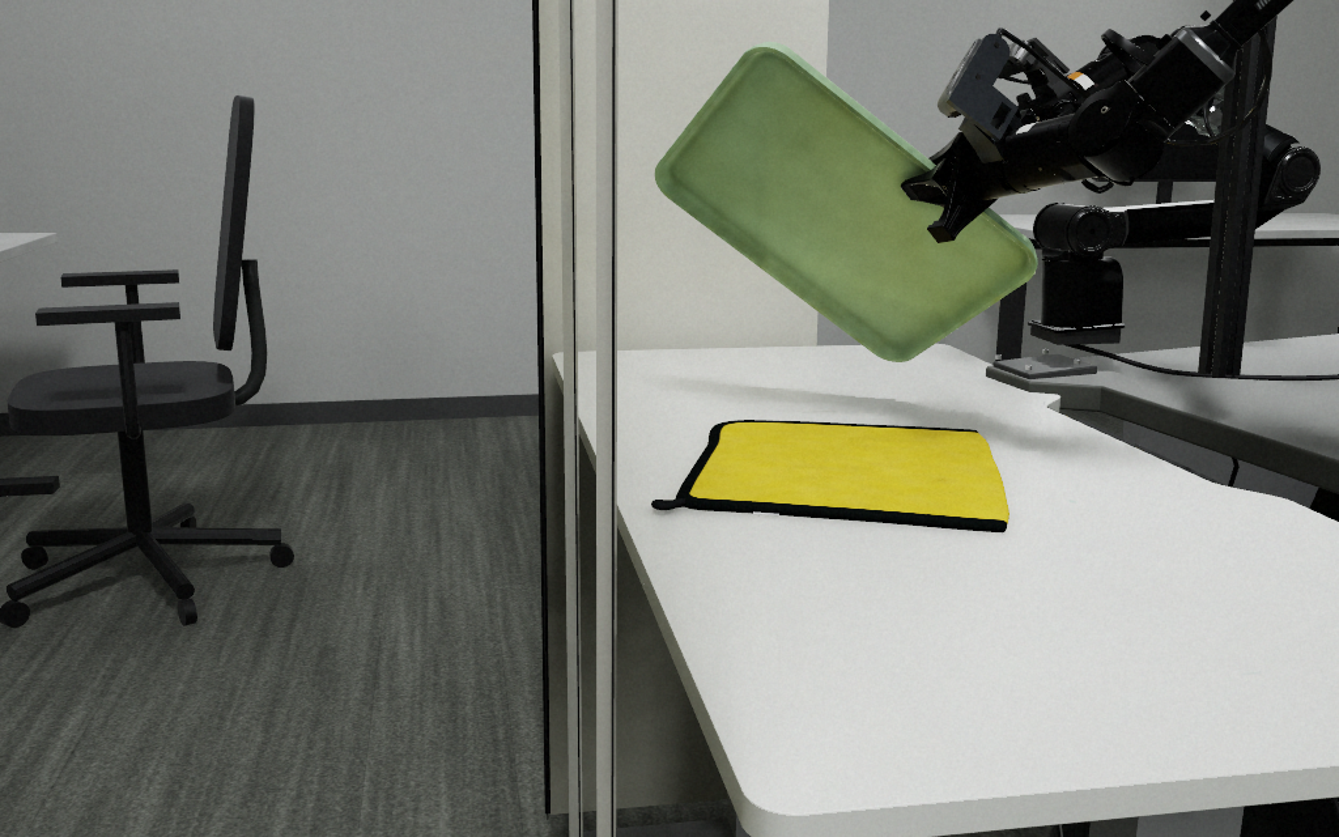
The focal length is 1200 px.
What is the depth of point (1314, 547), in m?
0.950
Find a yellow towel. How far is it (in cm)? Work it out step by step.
Location: (947, 478)
Edge pixels: (697, 461), (1002, 482)
Size in the image = sqrt((1002 - 697)**2 + (482 - 461)**2) = 306 px
Actual size ~ 28.1 cm
Distance = focal length * actual size / size in the image = 1200 * 28.1 / 306 = 110.2 cm
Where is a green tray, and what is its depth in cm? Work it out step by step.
Location: (858, 239)
Edge pixels: (704, 103), (972, 317)
Size in the image = sqrt((972 - 704)**2 + (317 - 103)**2) = 343 px
Actual size ~ 36.4 cm
Distance = focal length * actual size / size in the image = 1200 * 36.4 / 343 = 127.3 cm
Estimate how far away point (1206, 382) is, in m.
1.466
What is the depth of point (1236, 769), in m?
0.621
